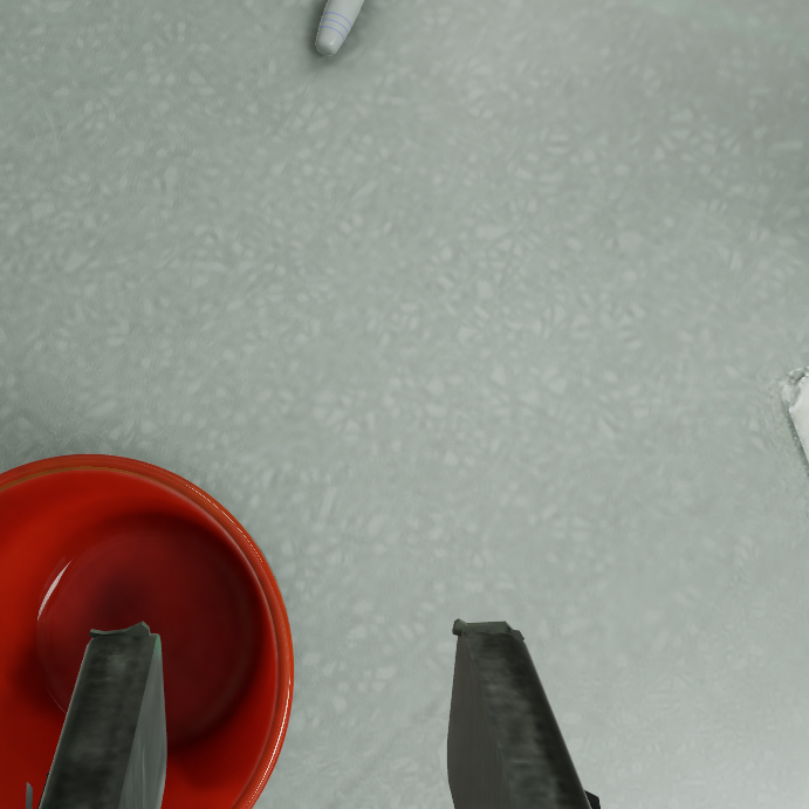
move needed by the fingertips to reach the white marker, gripper frame Answer: It's 1.4 cm right, 7.3 cm up and 22.1 cm forward.
Distance the end effector must still advance to draw level with the surface at (799, 532)? Answer: Around 13.8 cm to go.
Move the end effector until it points at the surface at (653, 751) — how far in each direction, sideways and vertical? Answer: Correction is 10.4 cm right and 11.7 cm down.
Quick one: is the surface at (803, 612) leftward of the tool tip? Answer: Nope
Please report the left/right offset of the surface at (799, 532) from the gripper. Answer: 15.2 cm right, more or less.
In gripper-forward terms, how far away is the surface at (653, 751) from the tips? Answer: The surface at (653, 751): 10.6 cm.
